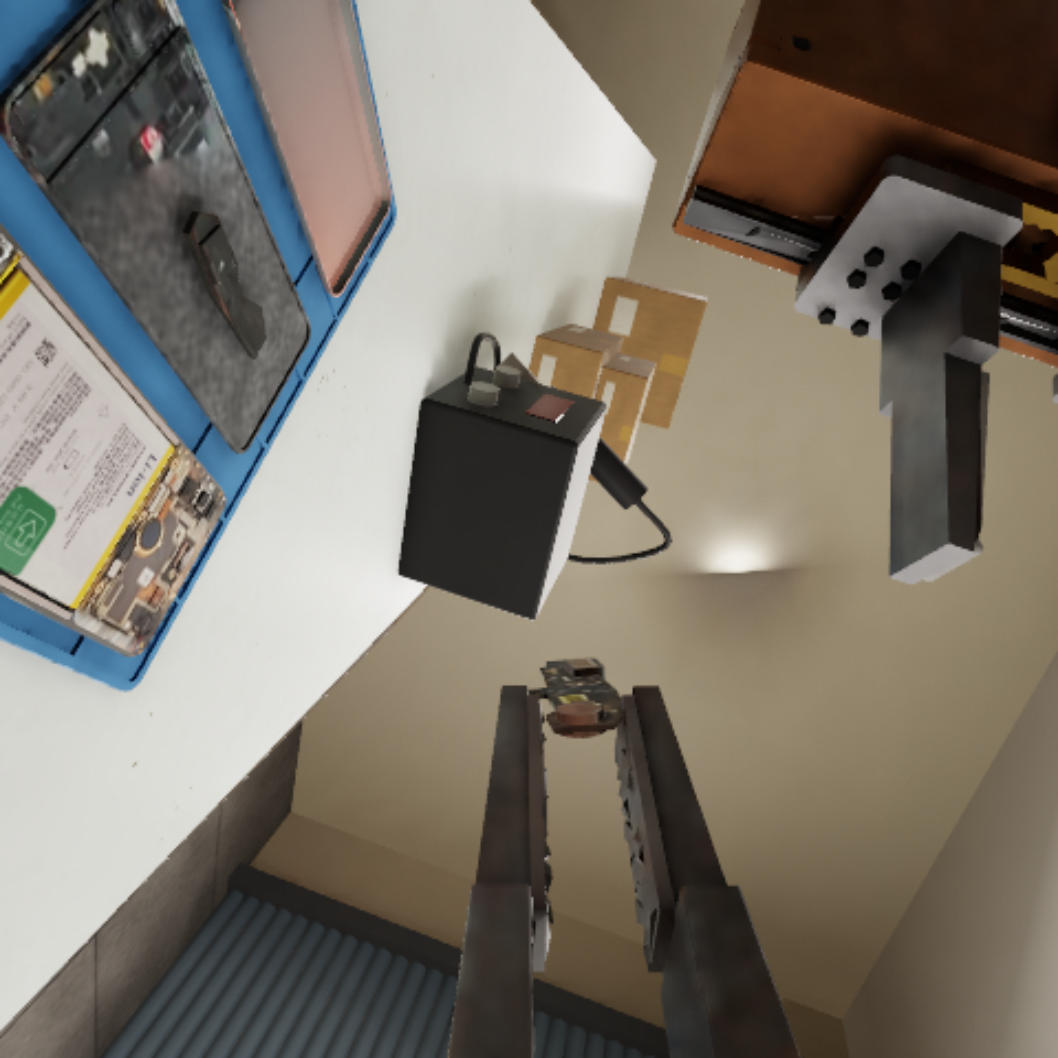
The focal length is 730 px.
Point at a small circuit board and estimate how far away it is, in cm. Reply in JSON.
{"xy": [583, 695], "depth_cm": 13.3}
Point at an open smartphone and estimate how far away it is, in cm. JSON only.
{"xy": [5, 459], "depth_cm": 19.6}
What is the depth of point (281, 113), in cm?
27.6
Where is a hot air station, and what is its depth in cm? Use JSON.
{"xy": [486, 441], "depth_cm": 54.1}
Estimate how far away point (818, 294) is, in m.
0.163
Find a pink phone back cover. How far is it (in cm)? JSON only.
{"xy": [283, 62], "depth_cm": 26.9}
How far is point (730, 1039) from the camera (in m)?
0.073
